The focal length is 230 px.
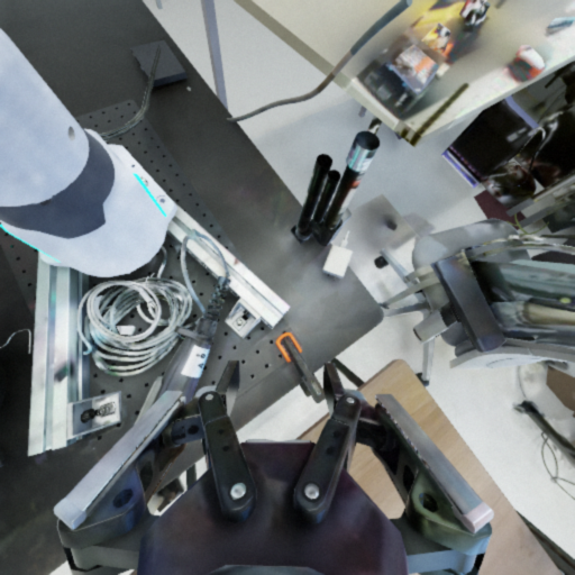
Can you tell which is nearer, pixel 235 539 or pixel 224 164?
pixel 235 539

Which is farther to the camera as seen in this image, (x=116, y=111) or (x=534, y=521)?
(x=534, y=521)

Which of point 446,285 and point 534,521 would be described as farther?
point 534,521

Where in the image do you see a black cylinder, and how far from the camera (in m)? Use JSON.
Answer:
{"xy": [179, 373], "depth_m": 0.294}

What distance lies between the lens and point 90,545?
74 mm

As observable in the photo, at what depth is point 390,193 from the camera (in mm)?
1484

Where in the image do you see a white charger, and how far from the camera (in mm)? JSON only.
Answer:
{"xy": [339, 263], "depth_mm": 399}

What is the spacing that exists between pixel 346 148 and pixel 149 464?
182.2 cm

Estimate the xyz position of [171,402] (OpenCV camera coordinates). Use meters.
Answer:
(-0.059, 0.059, 0.119)

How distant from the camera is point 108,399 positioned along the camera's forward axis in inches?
12.34

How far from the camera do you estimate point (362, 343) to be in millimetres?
1185

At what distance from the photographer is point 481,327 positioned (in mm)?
569

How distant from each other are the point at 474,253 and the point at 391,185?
0.86 metres

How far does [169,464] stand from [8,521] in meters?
0.38

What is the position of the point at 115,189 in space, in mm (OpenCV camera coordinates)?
(-188, -107, 254)

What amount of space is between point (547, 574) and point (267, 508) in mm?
670

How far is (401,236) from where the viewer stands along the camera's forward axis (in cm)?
139.9

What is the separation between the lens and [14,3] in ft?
1.76

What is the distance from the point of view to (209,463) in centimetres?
10.7
